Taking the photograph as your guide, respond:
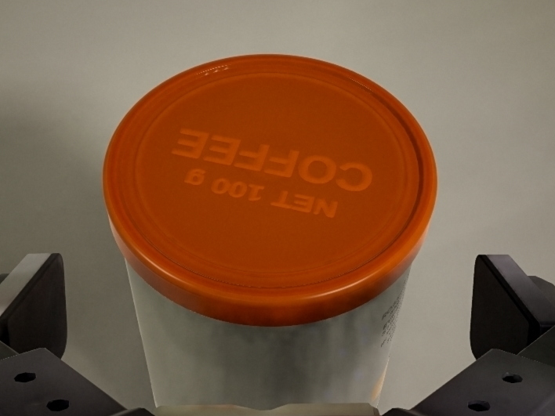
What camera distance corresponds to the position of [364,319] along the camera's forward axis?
0.618 feet

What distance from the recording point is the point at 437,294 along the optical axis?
12.91 inches

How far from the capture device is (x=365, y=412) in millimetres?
112

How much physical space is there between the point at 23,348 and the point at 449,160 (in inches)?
10.32

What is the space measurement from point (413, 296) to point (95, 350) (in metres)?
0.12

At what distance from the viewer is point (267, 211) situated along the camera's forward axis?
183mm

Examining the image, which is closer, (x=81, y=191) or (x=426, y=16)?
(x=81, y=191)

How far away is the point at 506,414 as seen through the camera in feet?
0.32

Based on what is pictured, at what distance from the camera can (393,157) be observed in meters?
0.19

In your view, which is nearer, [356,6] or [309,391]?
[309,391]

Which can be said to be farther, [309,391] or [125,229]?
[309,391]

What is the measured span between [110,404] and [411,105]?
316mm

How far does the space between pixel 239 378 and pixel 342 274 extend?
0.04 m

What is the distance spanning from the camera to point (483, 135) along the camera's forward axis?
0.38 meters

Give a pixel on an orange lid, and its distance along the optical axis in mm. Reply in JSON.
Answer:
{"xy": [264, 208], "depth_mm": 183}

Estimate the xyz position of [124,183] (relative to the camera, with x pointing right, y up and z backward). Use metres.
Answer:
(-0.034, 0.005, -0.187)

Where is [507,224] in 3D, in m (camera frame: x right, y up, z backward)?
(0.096, -0.007, -0.351)

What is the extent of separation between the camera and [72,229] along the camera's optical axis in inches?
13.58
